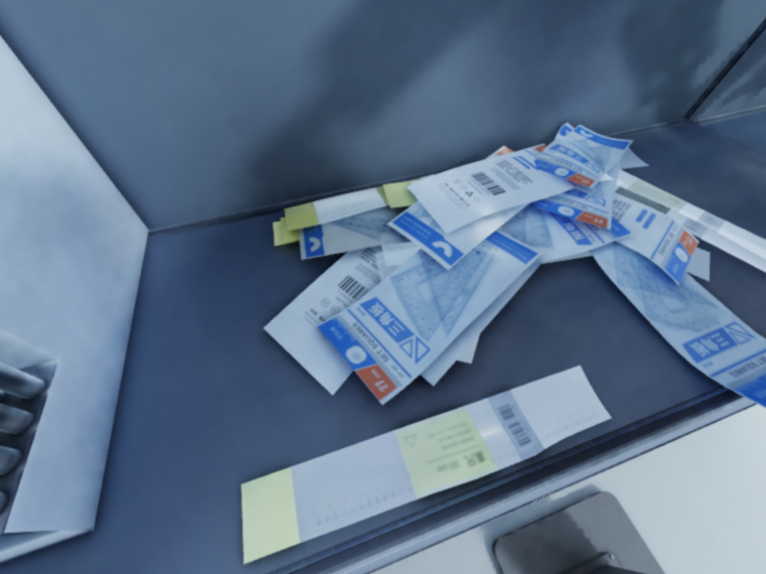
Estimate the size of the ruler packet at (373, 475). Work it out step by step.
True size ≈ 24.8 cm
Edge pixels: (242, 524), (596, 394)
Apparent size = √((596 − 242)² + (524 − 394)²) = 377 px
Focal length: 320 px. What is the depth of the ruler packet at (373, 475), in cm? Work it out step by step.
Depth = focal length × true size / apparent size = 320 × 24.8 / 377 = 21.1 cm
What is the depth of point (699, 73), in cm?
42.1
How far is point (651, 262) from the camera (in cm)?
29.6
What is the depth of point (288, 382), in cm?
23.8
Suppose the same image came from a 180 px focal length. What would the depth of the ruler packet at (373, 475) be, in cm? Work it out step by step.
Depth = focal length × true size / apparent size = 180 × 24.8 / 377 = 11.8 cm
